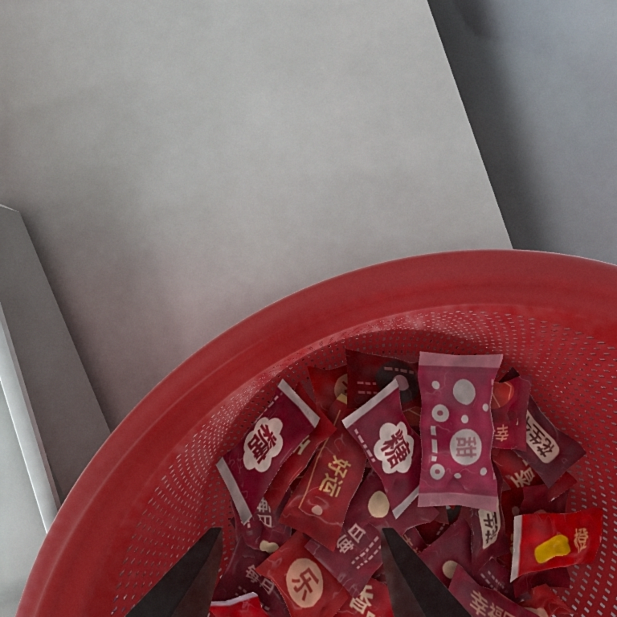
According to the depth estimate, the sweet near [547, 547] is 0.185 meters from the camera.
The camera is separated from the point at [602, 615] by 0.192 meters.
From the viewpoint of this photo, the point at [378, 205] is 0.213 meters away.
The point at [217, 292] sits 0.210 meters from the camera.
